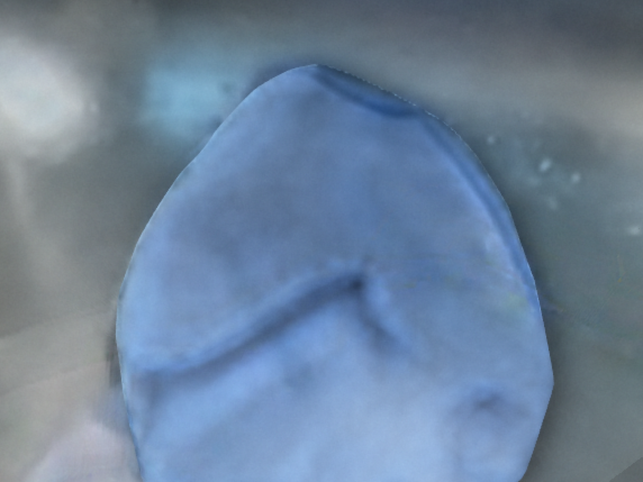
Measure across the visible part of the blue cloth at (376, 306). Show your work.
Physical span ≈ 11.0 cm
Edge pixels: (119, 362), (531, 273)
Apparent span = √((531 - 119)² + (362 - 273)²) = 422 px
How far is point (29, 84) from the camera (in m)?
0.24
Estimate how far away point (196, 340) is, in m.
0.18
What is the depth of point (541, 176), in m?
0.23
